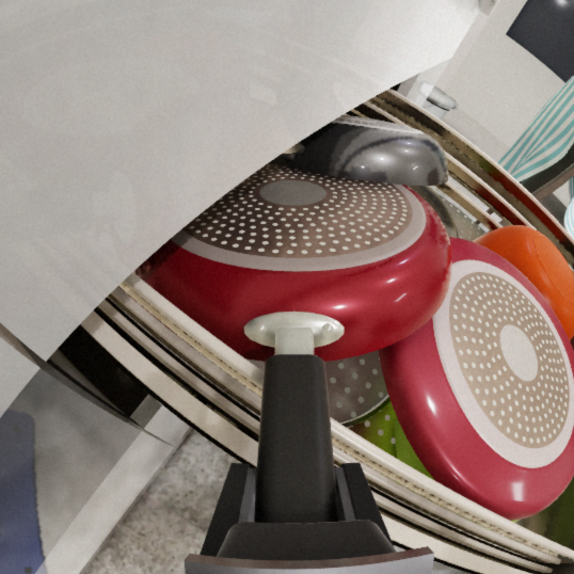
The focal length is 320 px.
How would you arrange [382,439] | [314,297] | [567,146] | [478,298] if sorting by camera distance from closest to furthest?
1. [314,297]
2. [478,298]
3. [382,439]
4. [567,146]

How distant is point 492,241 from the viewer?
0.359m

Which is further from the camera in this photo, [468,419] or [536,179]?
[536,179]

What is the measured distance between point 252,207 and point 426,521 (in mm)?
253

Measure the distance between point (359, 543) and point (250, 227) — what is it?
0.184 meters

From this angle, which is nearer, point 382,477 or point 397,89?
point 382,477

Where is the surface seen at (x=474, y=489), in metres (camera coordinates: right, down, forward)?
(0.112, 0.119, 0.141)

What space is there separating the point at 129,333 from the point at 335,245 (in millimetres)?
139

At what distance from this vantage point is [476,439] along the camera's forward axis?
6.22 inches

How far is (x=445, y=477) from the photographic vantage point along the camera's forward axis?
5.80 inches

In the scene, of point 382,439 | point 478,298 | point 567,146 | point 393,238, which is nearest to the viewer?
point 393,238

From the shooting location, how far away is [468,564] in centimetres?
13.0

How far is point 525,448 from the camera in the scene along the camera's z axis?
0.159 meters

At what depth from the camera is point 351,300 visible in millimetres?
159

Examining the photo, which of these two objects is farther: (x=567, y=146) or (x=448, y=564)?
(x=567, y=146)

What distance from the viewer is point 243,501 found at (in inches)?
3.24

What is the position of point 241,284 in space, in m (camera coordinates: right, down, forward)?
(-0.023, -0.001, 0.161)

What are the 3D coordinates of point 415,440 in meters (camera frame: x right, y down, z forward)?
(0.075, 0.088, 0.160)

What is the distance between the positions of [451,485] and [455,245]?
20.7cm

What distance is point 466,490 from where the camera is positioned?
0.141 m

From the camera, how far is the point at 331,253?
0.576 feet

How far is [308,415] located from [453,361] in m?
0.127
